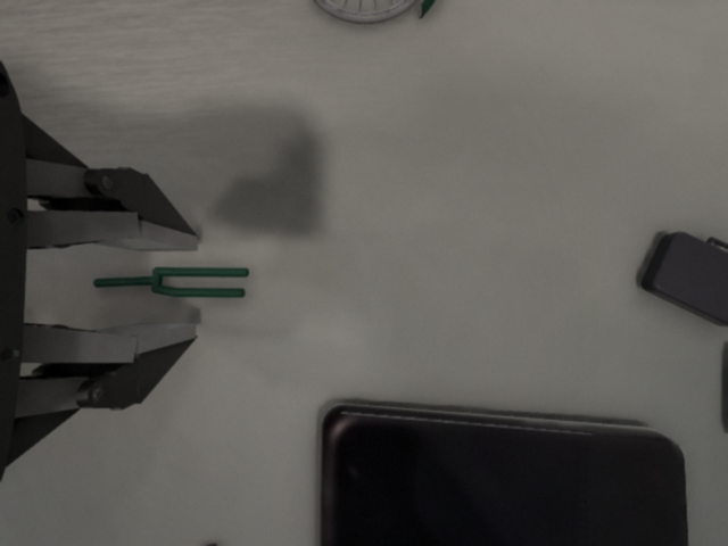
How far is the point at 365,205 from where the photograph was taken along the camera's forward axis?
0.554 feet

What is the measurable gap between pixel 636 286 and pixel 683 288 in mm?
16

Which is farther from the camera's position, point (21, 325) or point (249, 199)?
point (249, 199)

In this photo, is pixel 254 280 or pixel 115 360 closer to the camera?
pixel 115 360

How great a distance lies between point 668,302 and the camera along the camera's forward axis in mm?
161

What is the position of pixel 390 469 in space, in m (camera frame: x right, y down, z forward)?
(0.012, 0.086, 0.151)

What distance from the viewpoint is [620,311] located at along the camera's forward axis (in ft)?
0.54

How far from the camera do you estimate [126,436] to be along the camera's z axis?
0.17 meters

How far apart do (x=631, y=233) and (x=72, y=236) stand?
0.712ft

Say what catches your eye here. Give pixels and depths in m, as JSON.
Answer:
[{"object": "dark grey case", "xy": [684, 255], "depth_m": 0.154}, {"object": "spoked wheel", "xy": [339, 15], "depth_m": 0.170}]

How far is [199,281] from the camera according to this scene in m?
0.17

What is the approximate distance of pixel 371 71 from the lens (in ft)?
0.56

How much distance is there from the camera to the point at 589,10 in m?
0.17

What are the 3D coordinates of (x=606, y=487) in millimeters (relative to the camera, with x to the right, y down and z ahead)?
(103, 91, 146)

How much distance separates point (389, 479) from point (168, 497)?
10.7cm

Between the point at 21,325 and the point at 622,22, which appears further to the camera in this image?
the point at 622,22

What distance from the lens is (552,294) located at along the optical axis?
0.540 ft

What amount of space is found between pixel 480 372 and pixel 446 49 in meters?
0.16
